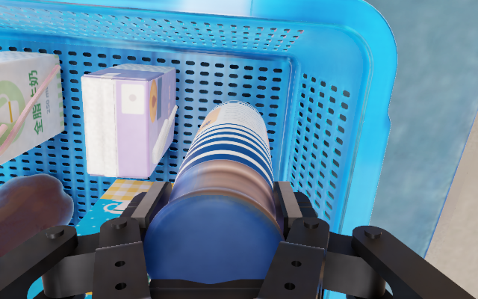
The arm's lateral step to align the jaws with the blue basket seen at (358, 31) is 70 millimeters to the right.
Looking through the wrist camera, the vertical separation between the gripper's forward line and the blue basket seen at (358, 31) is 75 millimeters up.
The depth of the blue basket seen at (358, 31) is 188 millimeters.
